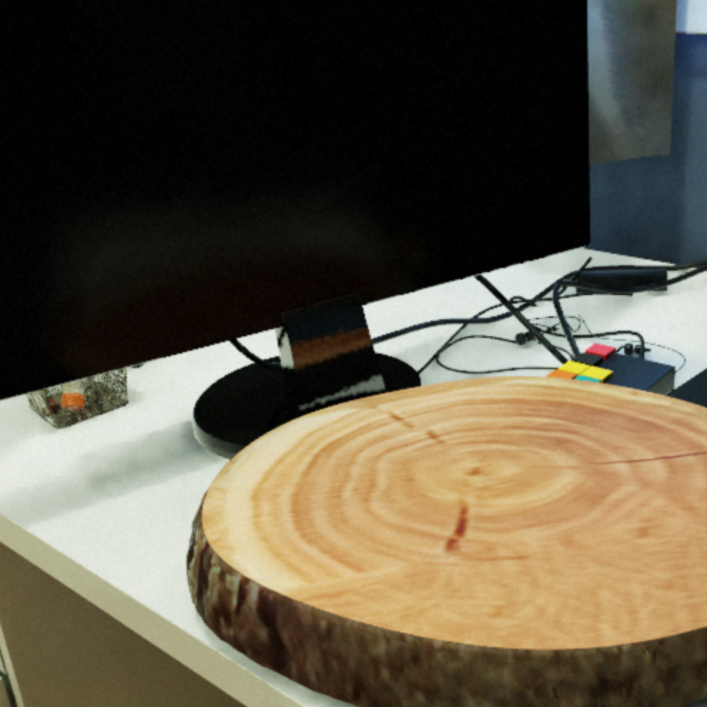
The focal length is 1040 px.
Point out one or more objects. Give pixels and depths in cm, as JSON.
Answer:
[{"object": "black cable", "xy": [569, 337], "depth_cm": 98.6}, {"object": "mesh pen holder", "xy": [100, 398], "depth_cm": 94.3}, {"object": "wood slice", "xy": [461, 499], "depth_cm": 66.3}, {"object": "black monitor", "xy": [57, 137], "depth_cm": 70.4}]

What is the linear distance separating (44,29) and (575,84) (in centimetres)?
44.9

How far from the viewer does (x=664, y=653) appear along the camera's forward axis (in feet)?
1.730

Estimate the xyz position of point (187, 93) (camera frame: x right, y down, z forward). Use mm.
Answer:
(-117, -183, 737)

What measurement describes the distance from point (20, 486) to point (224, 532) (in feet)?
0.877

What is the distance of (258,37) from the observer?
0.751 meters

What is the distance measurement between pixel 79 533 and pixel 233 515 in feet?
0.535

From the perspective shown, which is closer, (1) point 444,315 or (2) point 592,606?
(2) point 592,606

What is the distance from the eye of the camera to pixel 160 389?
0.990 metres

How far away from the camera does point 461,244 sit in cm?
89.1

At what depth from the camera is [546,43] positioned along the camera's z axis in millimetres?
874

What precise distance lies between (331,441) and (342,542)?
0.427 ft

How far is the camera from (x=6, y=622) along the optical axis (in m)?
0.971

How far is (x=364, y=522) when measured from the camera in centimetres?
64.9

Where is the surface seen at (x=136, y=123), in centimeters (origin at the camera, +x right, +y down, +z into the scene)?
(-15.0, -15.9, 72.6)

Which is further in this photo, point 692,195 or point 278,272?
point 692,195

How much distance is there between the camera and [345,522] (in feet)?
2.136

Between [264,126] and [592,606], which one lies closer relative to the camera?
[592,606]
